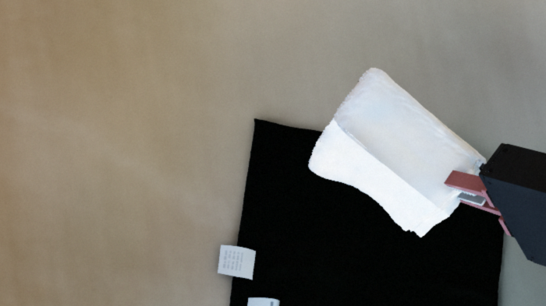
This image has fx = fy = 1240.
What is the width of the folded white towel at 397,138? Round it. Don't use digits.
sixteen centimetres
